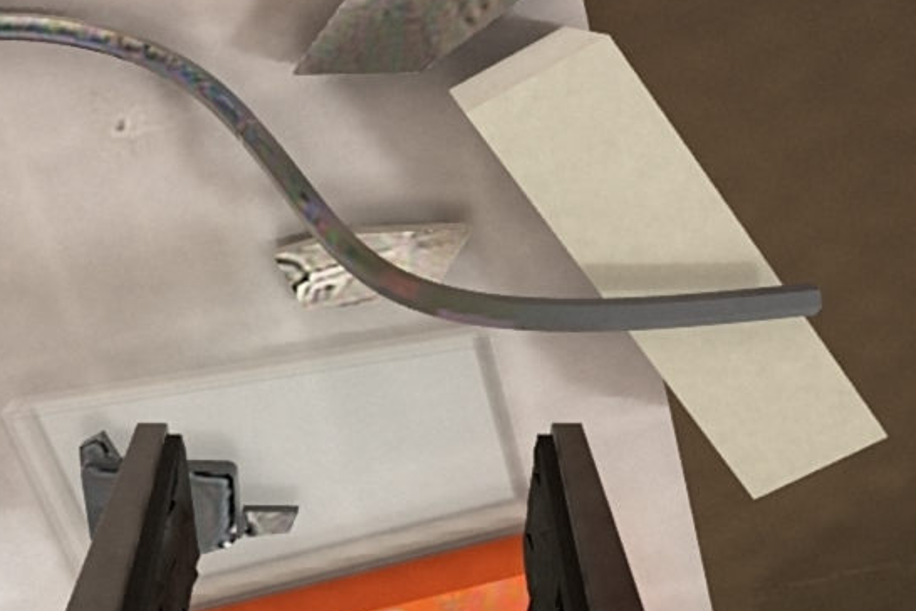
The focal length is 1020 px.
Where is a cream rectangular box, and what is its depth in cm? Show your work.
Pixel: (546, 123)
Edge pixels: (553, 230), (681, 141)
Apparent size = √((681 − 553)² + (230 − 141)²) = 156 px
Real size ≈ 2.5 cm
Depth = focal length × real size / apparent size = 1020 × 2.5 / 156 = 16.3 cm
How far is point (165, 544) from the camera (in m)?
0.123
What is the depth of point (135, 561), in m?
0.117
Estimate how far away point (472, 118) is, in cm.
16.4
